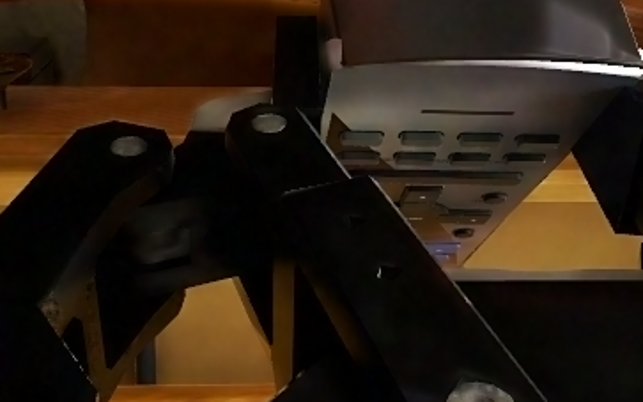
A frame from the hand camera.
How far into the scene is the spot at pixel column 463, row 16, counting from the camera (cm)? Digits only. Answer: 13.2
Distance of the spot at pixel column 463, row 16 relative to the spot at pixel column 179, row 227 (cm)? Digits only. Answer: 5.1
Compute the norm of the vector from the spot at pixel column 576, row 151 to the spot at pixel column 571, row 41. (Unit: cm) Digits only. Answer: 3.4
